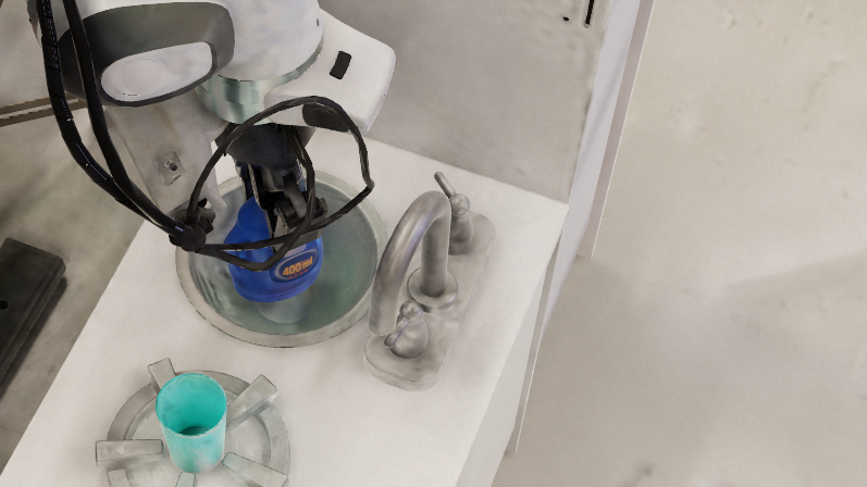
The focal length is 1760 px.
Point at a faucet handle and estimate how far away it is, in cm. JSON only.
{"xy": [407, 341], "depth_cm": 127.1}
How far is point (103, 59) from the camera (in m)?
1.02
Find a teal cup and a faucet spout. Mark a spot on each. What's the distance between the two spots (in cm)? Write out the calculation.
Teal cup: at (203, 398), depth ≈ 122.9 cm
Faucet spout: at (418, 220), depth ≈ 117.3 cm
Offset in the image plane ≈ 19.1 cm
Depth offset = 122.9 - 117.3 = 5.6 cm
Total distance = √(offset in the image plane² + depth offset²) = √(19.1² + 5.6²) = 19.9 cm
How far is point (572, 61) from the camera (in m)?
1.24
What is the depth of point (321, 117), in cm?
112.8
